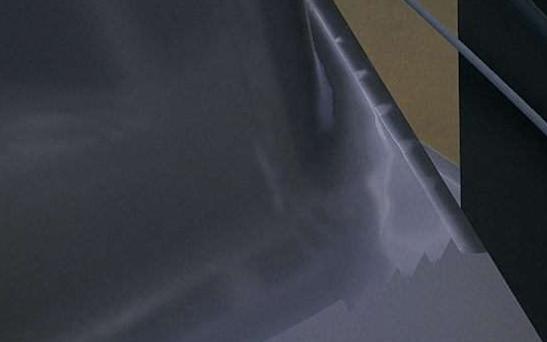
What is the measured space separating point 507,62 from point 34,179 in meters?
0.183

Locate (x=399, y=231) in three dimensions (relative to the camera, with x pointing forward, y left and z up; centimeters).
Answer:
(13.1, -3.1, -1.5)

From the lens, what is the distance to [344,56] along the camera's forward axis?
14.2 centimetres

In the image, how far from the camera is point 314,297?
0.403 feet

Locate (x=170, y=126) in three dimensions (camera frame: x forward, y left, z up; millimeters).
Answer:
(94, 19, 8)

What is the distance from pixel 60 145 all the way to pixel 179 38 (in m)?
0.028

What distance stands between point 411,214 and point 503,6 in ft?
0.352

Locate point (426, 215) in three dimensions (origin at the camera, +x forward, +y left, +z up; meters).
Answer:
(0.133, -0.038, -0.011)

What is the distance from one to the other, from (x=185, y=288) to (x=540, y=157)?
0.536 ft

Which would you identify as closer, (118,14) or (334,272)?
(118,14)

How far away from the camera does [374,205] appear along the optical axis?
0.131 metres

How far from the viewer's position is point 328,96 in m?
0.128

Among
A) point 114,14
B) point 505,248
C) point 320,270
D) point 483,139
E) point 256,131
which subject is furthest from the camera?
point 505,248

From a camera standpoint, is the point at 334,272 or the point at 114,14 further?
the point at 334,272

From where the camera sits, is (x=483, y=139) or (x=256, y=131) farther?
(x=483, y=139)

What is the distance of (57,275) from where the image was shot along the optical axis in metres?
0.099

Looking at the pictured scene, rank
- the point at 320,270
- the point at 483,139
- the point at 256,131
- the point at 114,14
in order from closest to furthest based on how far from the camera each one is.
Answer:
1. the point at 114,14
2. the point at 256,131
3. the point at 320,270
4. the point at 483,139

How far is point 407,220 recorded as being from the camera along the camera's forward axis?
13.2 cm

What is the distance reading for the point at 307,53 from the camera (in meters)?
0.111

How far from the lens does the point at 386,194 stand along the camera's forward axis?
0.435 ft

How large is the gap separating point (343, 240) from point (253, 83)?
0.048 m

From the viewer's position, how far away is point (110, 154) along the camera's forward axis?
0.300 ft
